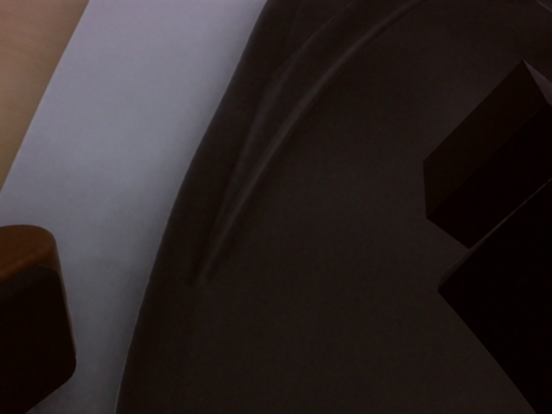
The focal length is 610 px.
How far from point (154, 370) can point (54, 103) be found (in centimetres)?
8.8

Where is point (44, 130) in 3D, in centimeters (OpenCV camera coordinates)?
(-5.9, -1.9, 15.5)

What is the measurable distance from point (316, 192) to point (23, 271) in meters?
0.067

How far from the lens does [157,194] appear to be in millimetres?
154

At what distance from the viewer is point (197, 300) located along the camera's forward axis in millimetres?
114

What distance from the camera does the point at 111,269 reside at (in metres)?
0.139

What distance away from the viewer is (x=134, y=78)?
0.572ft

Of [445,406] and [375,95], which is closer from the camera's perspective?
[445,406]

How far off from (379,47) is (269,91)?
0.054 meters

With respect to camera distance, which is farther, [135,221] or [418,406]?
[135,221]

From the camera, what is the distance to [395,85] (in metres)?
0.174

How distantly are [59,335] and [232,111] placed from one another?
0.071 m

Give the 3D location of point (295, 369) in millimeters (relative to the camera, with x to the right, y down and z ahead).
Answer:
(4, 30, 111)

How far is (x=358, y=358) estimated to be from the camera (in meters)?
0.117

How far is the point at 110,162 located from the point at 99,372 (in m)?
0.055

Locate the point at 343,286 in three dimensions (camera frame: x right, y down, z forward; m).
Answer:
(0.014, 0.016, 0.125)

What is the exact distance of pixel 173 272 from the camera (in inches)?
4.62

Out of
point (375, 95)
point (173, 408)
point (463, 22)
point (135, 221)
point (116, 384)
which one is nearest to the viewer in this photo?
point (173, 408)

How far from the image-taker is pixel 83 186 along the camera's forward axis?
149 millimetres

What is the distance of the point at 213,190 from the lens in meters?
0.130

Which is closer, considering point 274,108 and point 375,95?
point 274,108

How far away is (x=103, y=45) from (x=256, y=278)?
97 millimetres

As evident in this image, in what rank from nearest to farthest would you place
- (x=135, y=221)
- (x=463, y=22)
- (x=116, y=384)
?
(x=116, y=384) → (x=135, y=221) → (x=463, y=22)
